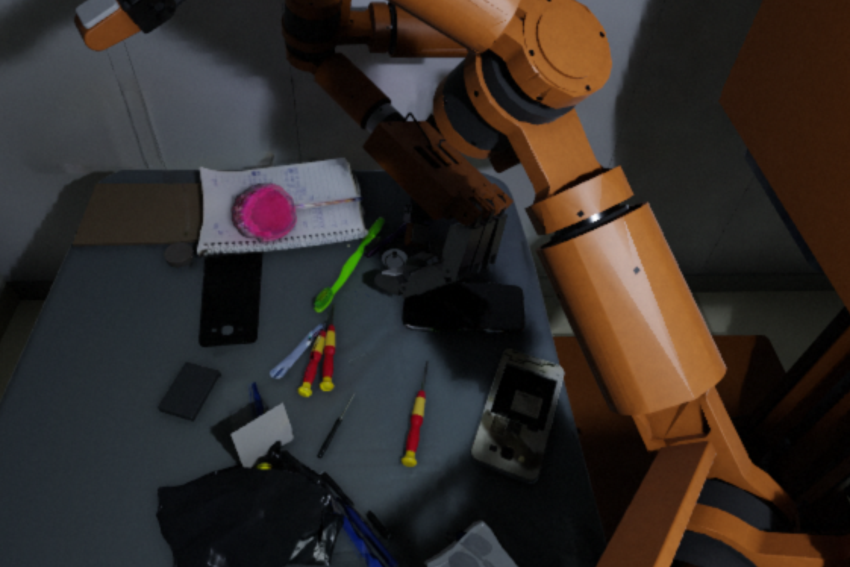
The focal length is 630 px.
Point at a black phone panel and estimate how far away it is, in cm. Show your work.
Position in the image: (241, 284)
Endpoints: (201, 297), (260, 301)
Span in the image = sqrt((260 - 201)**2 + (301 - 297)**2) = 59 px
Actual span ~ 7.4 cm
Distance from the camera = focal length * actual span / span in the image = 630 * 7.4 / 59 = 79.0 cm
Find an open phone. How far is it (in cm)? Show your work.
Position in the image: (529, 410)
Endpoints: (485, 404), (551, 426)
Span in the image = sqrt((551 - 485)**2 + (426 - 404)**2) = 70 px
Actual span ~ 7.4 cm
Distance from the camera = focal length * actual span / span in the image = 630 * 7.4 / 70 = 66.6 cm
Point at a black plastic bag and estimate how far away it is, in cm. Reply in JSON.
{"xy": [271, 505], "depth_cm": 58.0}
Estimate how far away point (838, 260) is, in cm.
50.0
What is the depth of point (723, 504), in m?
0.336
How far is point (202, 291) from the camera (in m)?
0.796
